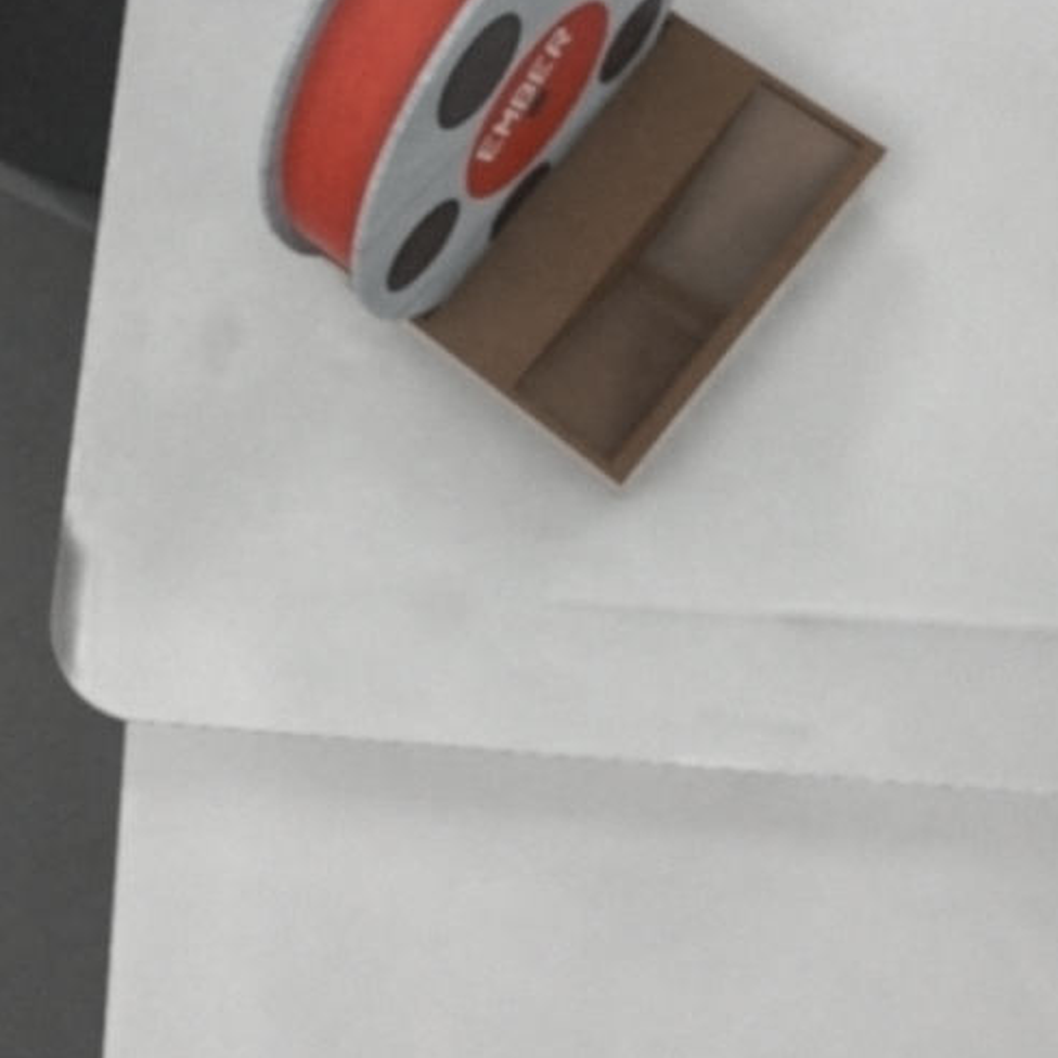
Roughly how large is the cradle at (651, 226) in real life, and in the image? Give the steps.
Physical span ≈ 15.5 cm
Edge pixels: (505, 411), (773, 74)
Apparent span = √((773 − 505)² + (411 − 74)²) = 431 px
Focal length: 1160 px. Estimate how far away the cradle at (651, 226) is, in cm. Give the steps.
Depth = focal length × physical span ÷ apparent span = 1160 × 15.5 ÷ 431 = 41.7 cm
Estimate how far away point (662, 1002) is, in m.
0.439
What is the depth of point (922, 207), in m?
0.443
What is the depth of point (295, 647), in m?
0.444
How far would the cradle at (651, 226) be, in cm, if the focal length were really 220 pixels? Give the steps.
Depth = focal length × physical span ÷ apparent span = 220 × 15.5 ÷ 431 = 7.9 cm
